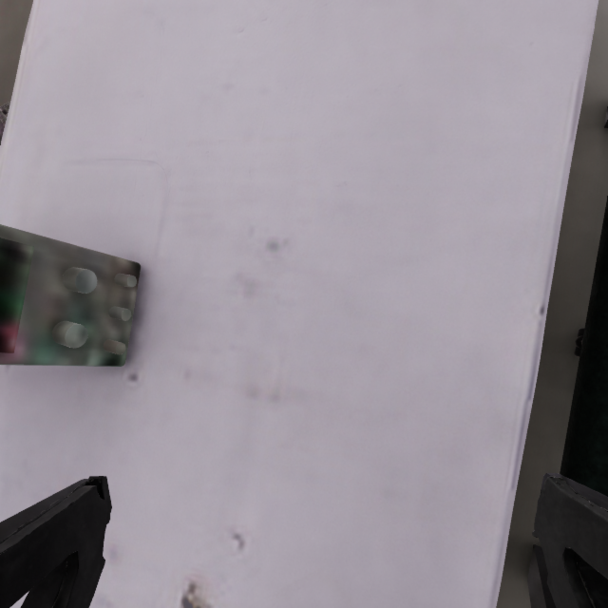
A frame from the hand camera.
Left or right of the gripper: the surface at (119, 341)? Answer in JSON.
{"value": "left"}
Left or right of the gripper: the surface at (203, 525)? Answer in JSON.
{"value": "left"}
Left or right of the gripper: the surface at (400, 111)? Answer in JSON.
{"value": "right"}
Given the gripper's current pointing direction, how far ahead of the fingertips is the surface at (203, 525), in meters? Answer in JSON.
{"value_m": 0.138}
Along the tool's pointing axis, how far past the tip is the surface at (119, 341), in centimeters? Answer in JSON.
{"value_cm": 20.9}
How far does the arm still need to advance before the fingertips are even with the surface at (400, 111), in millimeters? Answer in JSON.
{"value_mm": 214}
